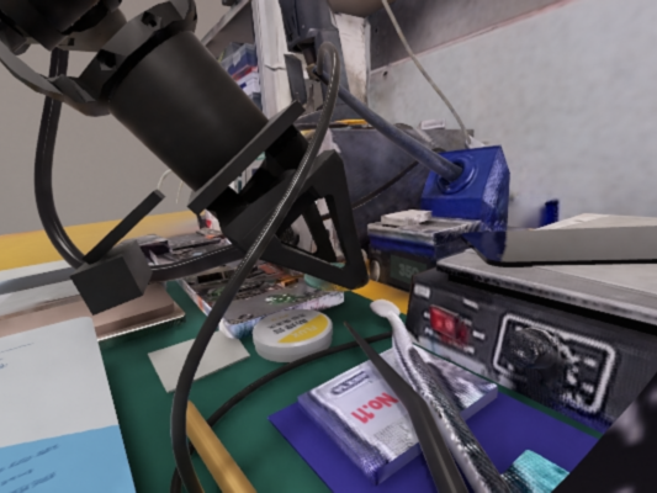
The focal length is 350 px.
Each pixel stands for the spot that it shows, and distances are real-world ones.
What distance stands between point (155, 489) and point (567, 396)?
16.3 cm

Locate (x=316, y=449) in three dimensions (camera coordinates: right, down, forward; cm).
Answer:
(-0.5, 7.7, 13.2)

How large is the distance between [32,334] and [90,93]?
0.411ft

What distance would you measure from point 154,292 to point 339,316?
0.156m

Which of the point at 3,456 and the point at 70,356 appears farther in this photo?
the point at 70,356

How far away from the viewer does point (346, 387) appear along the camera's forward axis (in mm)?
157

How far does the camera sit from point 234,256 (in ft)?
0.964

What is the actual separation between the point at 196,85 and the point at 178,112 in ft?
0.049

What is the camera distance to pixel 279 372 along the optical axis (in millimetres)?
180

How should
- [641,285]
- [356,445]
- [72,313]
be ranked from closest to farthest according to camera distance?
[356,445] → [641,285] → [72,313]

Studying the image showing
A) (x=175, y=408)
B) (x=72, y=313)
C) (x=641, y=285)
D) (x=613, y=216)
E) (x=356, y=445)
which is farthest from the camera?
(x=613, y=216)

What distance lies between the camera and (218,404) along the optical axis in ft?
0.536

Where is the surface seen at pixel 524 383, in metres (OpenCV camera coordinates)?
(0.088, 0.062, 0.158)

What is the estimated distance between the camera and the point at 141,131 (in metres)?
0.161

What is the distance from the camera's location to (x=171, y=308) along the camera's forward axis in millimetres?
257

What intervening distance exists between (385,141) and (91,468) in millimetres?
312

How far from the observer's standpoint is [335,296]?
26.5cm

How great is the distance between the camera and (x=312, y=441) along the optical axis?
13.6 cm

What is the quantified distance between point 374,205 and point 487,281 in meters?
0.176

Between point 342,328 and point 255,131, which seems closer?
point 255,131

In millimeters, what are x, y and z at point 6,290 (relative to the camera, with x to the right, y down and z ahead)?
(-307, 42, 323)

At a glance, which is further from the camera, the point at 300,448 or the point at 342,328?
the point at 342,328

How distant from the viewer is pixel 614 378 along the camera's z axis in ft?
0.437
